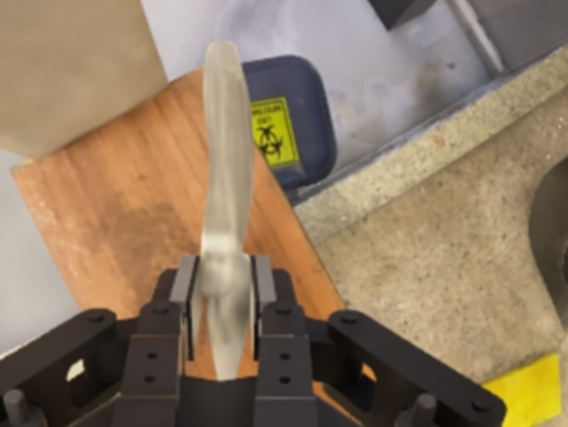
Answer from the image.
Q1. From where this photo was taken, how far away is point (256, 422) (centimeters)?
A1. Depth: 9.4 cm.

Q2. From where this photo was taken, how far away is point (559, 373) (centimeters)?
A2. Depth: 53.5 cm.

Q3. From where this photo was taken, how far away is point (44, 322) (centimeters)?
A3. Depth: 127.5 cm.

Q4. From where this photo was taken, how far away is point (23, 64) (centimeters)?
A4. Depth: 13.7 cm.

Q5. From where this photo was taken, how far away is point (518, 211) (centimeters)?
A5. Depth: 53.0 cm.

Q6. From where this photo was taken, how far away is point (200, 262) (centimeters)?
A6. Depth: 18.5 cm.

